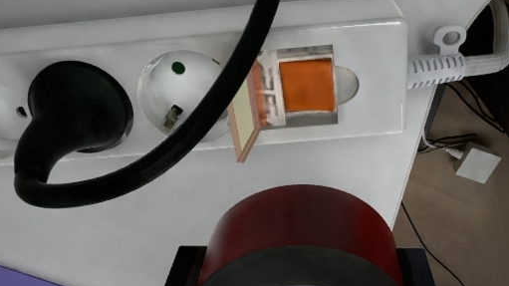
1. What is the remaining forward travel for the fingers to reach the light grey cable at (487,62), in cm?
10.6 cm.
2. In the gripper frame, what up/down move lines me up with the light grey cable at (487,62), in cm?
Up by 2.3 cm.
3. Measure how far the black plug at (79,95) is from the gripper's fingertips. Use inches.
4.2 in.
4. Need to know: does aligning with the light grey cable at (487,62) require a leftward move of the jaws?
Nope.
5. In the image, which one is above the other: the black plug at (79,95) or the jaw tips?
The black plug at (79,95).
